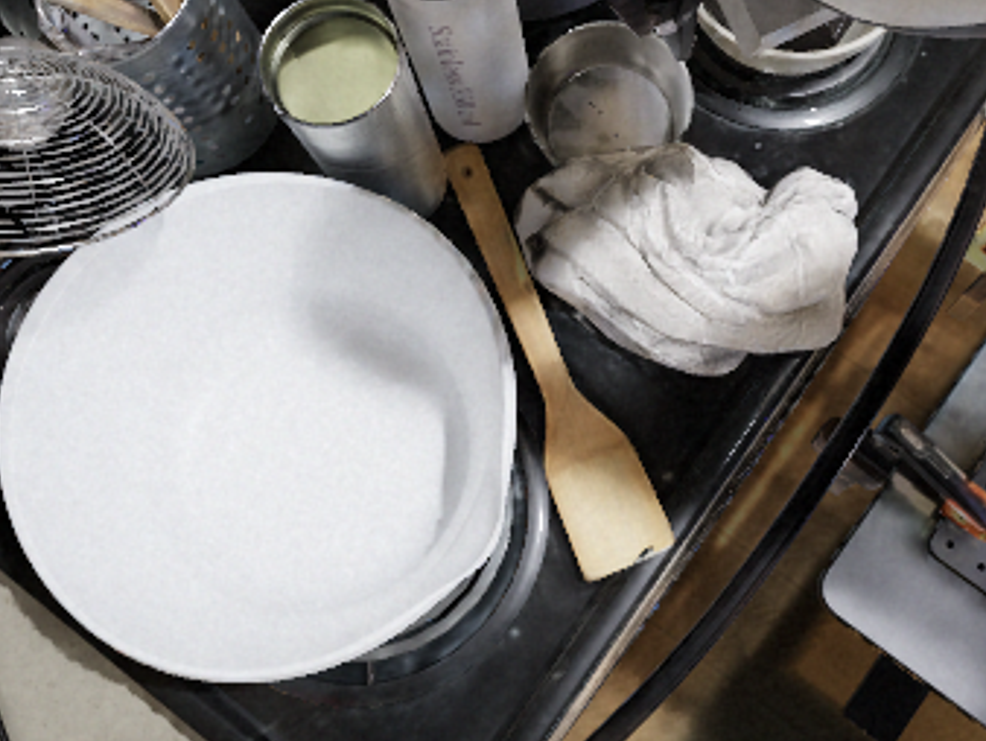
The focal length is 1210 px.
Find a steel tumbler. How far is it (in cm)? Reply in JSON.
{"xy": [351, 83], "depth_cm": 74.7}
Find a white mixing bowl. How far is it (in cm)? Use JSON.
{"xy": [313, 386], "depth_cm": 78.1}
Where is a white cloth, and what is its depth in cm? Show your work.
Location: (625, 264)
Opposite edges: (516, 226), (845, 288)
Size in pixels = √((845 − 516)² + (288 − 226)²) = 335 px
Actual size ≈ 21.2 cm
Distance from the camera = focal length × actual size ÷ size in pixels = 1210 × 21.2 ÷ 335 = 76.6 cm
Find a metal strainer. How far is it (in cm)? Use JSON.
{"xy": [173, 121], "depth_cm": 59.3}
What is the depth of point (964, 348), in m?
1.681
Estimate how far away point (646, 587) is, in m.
0.741
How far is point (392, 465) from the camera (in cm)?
76.4
